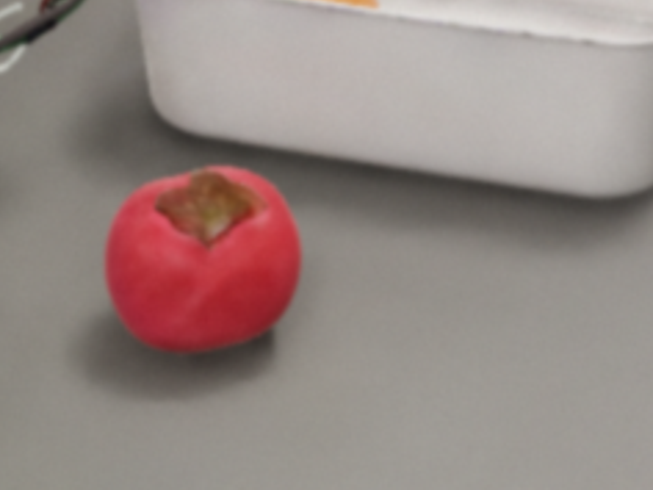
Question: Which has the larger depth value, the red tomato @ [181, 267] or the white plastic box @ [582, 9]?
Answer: white plastic box

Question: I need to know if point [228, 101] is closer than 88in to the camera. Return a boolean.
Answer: true

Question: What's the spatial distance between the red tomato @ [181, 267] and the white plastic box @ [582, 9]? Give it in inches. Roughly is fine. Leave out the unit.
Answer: 15

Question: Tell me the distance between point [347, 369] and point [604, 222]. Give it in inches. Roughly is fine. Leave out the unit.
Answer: 7

